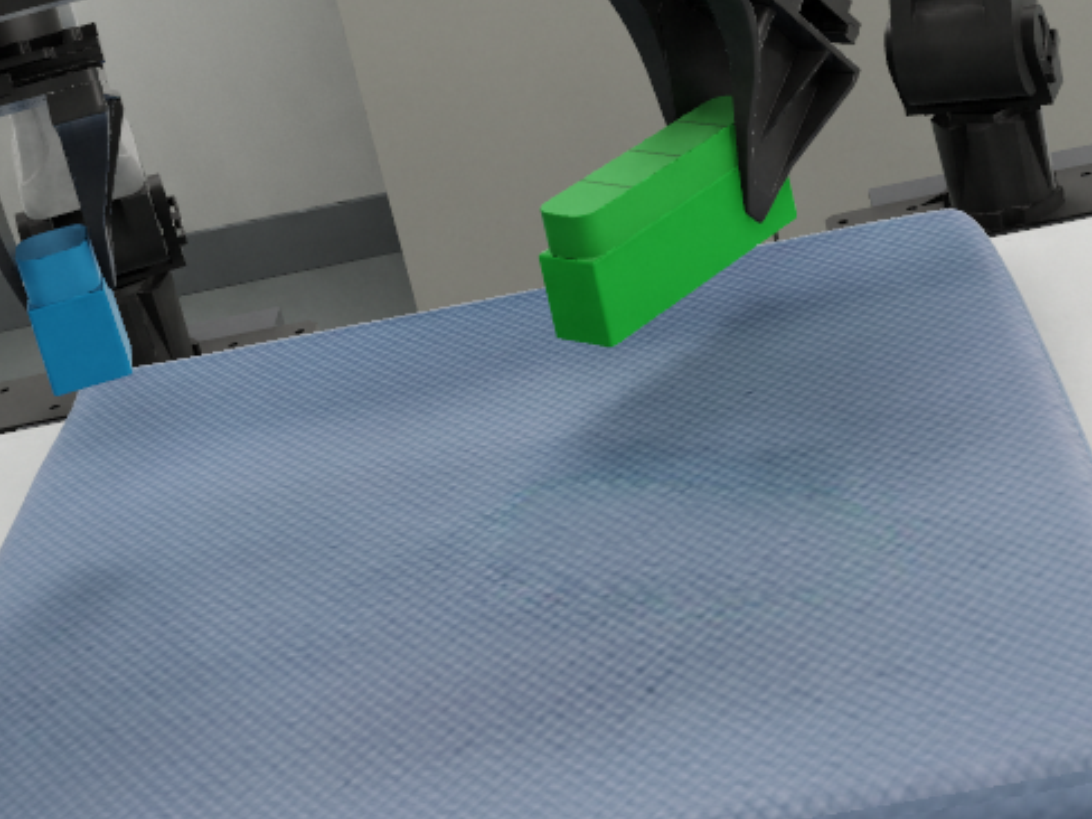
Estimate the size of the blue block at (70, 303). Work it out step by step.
Real size ≈ 6.5 cm
Opposite edges: (47, 230), (96, 384)
Apparent size = √((96 - 47)² + (384 - 230)²) = 162 px
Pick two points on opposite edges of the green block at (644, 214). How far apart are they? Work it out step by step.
Real size ≈ 6.6 cm
Opposite edges: (609, 161), (695, 290)
Apparent size = √((695 - 609)² + (290 - 161)²) = 155 px
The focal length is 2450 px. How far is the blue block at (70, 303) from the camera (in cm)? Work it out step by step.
Depth = focal length · real size / apparent size = 2450 · 6.5 / 162 = 98.3 cm
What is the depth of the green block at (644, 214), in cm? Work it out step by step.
Depth = focal length · real size / apparent size = 2450 · 6.6 / 155 = 104.3 cm
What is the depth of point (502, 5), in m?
2.87
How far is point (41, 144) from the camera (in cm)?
129.0
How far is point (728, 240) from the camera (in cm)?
105.6
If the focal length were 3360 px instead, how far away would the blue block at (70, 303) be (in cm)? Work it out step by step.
Depth = focal length · real size / apparent size = 3360 · 6.5 / 162 = 134.8 cm
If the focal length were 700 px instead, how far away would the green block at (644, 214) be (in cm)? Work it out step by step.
Depth = focal length · real size / apparent size = 700 · 6.6 / 155 = 29.8 cm
